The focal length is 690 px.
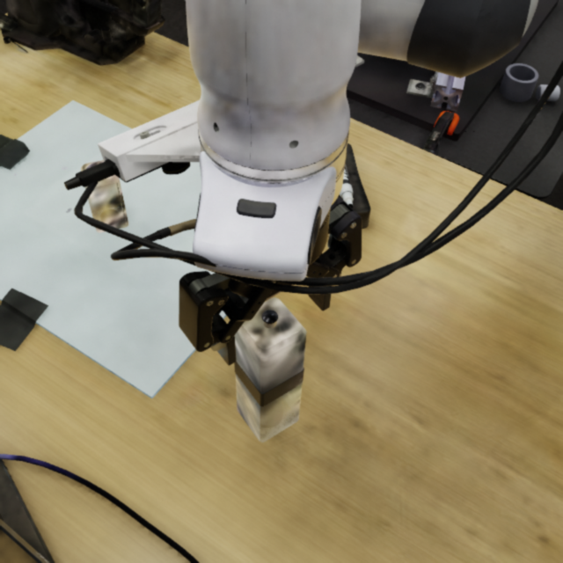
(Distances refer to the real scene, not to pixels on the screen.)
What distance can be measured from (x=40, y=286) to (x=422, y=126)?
594 millimetres

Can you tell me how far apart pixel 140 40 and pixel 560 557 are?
0.885 metres

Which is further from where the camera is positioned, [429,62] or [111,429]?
[111,429]

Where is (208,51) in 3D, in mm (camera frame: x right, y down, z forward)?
(-35, -110, 333)

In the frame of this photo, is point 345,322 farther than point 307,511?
Yes

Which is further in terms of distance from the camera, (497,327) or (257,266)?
(497,327)

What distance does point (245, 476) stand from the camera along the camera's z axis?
637mm

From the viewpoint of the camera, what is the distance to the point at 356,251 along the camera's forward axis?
1.776 ft

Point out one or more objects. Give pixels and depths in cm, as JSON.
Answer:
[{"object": "black tape", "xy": [16, 318], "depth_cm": 73.8}]

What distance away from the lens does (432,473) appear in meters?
0.643

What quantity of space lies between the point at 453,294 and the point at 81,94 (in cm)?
59.1

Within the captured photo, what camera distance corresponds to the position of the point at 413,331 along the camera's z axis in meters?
0.744

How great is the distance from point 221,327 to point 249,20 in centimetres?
25.4

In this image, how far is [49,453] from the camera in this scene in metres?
0.646

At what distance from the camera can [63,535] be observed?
599mm

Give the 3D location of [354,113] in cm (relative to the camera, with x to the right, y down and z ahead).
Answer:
(11.0, -25.4, 105.2)

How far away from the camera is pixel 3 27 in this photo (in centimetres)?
106.9

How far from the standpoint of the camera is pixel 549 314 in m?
0.763
